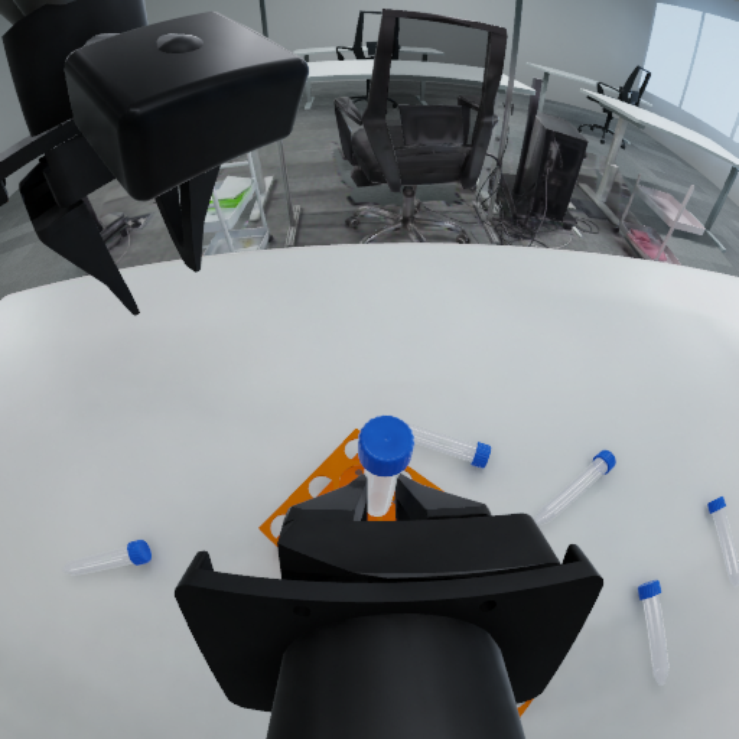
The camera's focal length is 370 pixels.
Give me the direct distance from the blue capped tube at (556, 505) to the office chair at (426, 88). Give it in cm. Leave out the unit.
113.5
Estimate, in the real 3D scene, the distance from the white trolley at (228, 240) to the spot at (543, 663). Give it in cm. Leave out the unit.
143.8
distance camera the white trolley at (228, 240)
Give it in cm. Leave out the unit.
126.5
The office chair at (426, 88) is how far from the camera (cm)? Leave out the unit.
88.5
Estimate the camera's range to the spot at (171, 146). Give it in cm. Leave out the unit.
5.0
